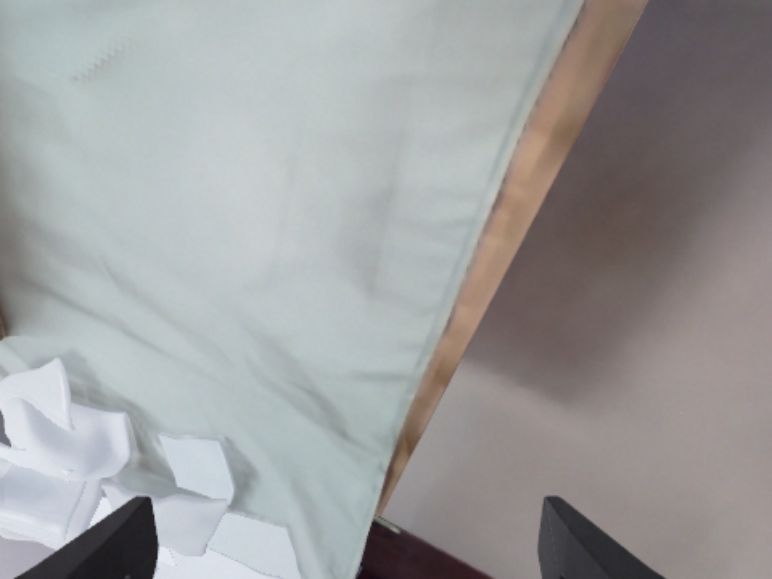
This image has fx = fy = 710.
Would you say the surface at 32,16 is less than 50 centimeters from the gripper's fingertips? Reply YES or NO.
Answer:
YES
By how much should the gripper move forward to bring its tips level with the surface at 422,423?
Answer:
Around 28 centimeters forward.
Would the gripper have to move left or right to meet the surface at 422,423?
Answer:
Hmm, right.
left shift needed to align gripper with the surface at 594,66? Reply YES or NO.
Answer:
NO
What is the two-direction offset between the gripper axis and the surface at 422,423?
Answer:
Move 4 centimeters right and 17 centimeters down.
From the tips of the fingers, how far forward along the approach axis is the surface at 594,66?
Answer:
20 centimeters or so.
